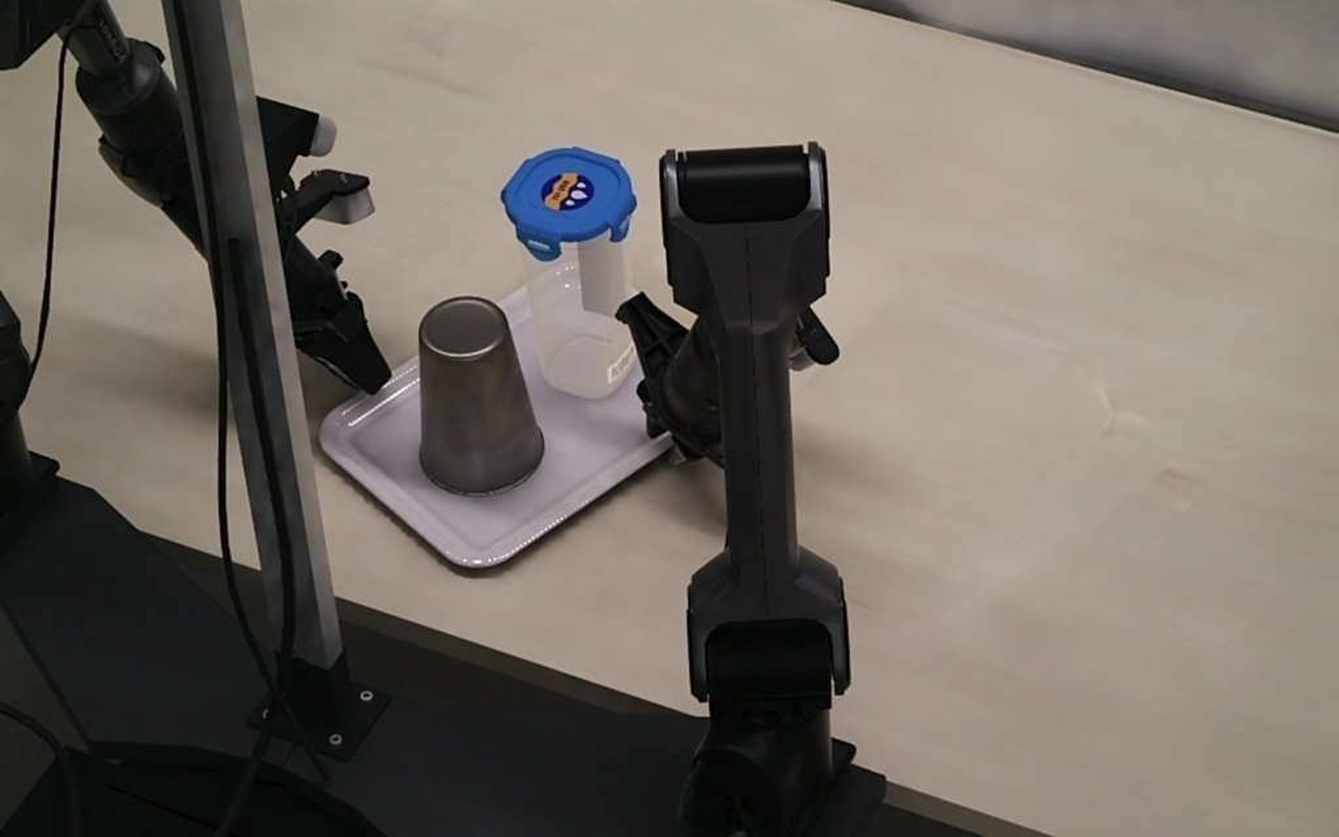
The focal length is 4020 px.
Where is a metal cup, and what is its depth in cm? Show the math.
Location: (458, 364)
Edge pixels: (481, 298), (481, 496)
Apparent size = 496 − 298 = 198 px
Real size ≈ 14.3 cm
Distance = focal length × real size / apparent size = 4020 × 14.3 / 198 = 290.3 cm
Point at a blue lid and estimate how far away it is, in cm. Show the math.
Location: (590, 185)
Edge pixels: (508, 217), (631, 182)
Apparent size = √((631 − 508)² + (217 − 182)²) = 128 px
Real size ≈ 8.7 cm
Distance = focal length × real size / apparent size = 4020 × 8.7 / 128 = 273.2 cm
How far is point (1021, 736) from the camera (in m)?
2.60
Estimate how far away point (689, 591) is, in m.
2.42
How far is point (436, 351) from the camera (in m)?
2.70
